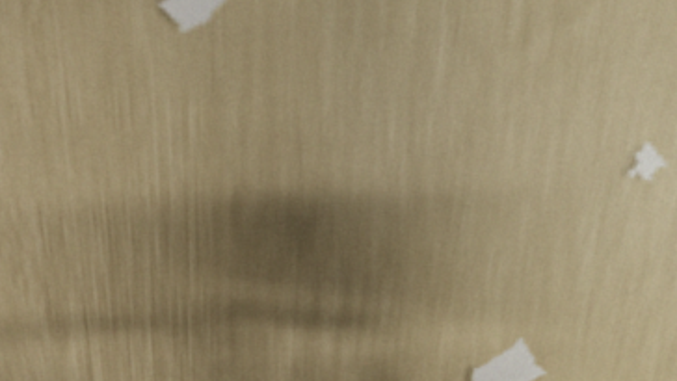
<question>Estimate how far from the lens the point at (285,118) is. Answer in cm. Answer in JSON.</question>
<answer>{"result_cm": 14.0}</answer>
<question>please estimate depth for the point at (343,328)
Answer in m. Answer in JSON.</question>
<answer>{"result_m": 0.159}</answer>
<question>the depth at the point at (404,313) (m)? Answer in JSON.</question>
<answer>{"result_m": 0.155}</answer>
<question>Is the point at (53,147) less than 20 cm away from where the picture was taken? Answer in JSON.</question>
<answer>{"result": true}</answer>
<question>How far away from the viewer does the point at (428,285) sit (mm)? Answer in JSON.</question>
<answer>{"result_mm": 151}</answer>
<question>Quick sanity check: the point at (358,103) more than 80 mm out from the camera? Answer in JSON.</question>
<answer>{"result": true}</answer>
